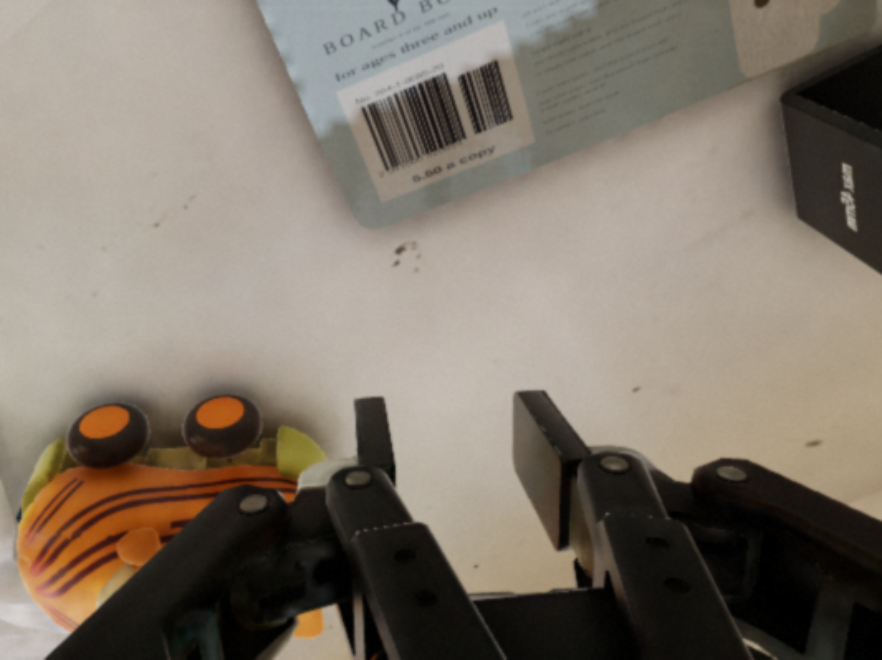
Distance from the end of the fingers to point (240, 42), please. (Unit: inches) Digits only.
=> 4.9
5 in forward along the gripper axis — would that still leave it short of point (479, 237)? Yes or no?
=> No
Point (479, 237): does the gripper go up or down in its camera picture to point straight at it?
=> up
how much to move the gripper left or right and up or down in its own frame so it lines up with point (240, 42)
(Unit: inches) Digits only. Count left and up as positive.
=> +2.1, +3.7
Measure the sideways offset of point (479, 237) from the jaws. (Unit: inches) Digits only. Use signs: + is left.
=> -0.9
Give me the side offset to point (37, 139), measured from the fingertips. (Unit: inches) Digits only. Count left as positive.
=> +4.6
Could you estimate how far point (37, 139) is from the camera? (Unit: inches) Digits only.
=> 8.1
